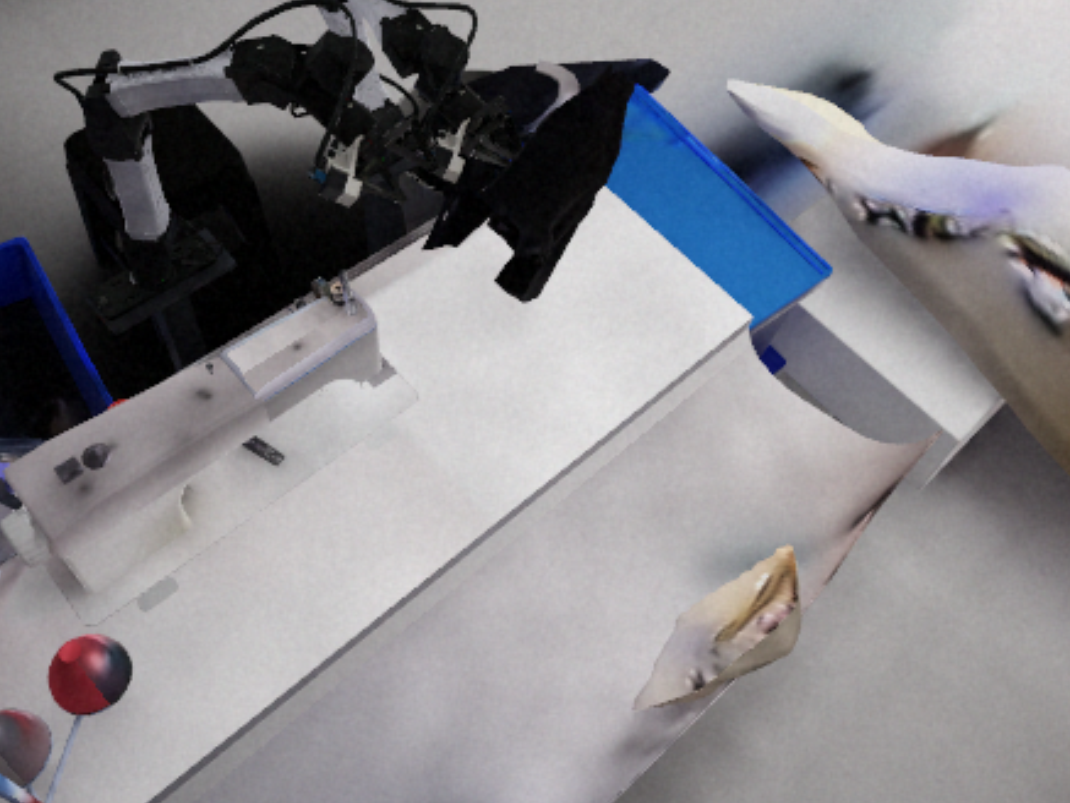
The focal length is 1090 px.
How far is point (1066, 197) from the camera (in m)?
2.354
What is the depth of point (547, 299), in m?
1.889
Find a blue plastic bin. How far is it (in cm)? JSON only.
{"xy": [8, 280], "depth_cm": 231.0}
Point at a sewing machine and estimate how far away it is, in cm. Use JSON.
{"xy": [302, 380], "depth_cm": 152.0}
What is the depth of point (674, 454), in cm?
188.0
